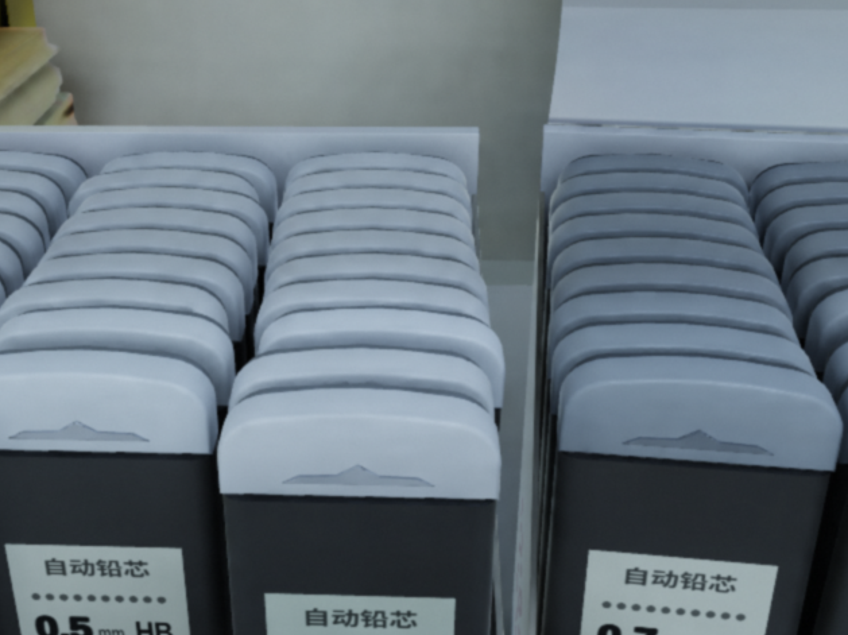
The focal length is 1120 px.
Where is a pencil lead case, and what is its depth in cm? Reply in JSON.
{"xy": [386, 603], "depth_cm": 13.8}
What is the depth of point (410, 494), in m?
0.132
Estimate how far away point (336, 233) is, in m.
0.172
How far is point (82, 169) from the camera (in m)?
0.209
